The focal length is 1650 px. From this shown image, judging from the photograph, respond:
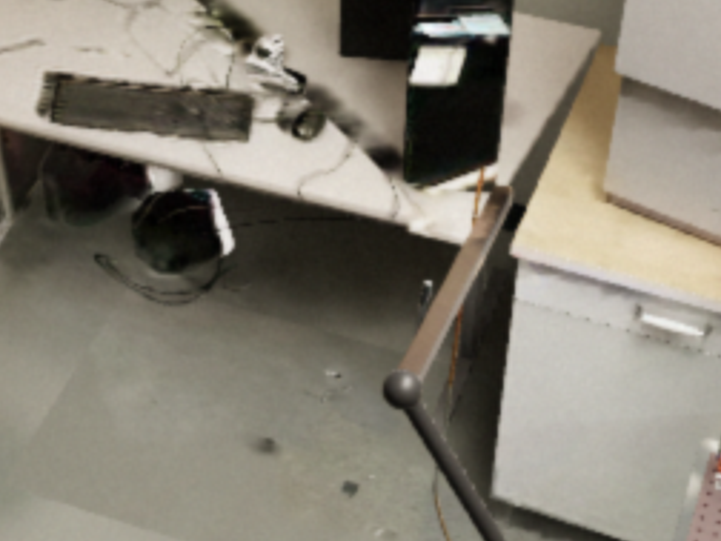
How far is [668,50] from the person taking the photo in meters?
2.726

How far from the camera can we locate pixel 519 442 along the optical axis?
3413mm

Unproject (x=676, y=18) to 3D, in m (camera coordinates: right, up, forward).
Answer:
(0.507, 0.404, 2.679)

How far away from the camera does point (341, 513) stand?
3670mm

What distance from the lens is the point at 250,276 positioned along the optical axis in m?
4.193

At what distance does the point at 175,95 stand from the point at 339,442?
89.2 cm

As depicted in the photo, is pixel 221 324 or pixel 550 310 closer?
pixel 550 310

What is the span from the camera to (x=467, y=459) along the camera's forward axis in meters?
3.788

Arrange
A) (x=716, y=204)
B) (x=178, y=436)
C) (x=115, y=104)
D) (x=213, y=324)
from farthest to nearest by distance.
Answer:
(x=213, y=324), (x=178, y=436), (x=115, y=104), (x=716, y=204)

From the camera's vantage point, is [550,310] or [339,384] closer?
[550,310]

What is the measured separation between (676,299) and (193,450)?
130.8 cm

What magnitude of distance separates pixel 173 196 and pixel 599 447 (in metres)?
1.332

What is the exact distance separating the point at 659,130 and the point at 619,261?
0.823 ft

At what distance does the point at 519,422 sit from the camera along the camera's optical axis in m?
3.371

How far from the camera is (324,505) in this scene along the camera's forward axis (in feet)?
12.092

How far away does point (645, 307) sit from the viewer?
3.027 meters

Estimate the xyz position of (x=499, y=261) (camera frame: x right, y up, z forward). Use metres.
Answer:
(0.354, 0.022, 4.247)
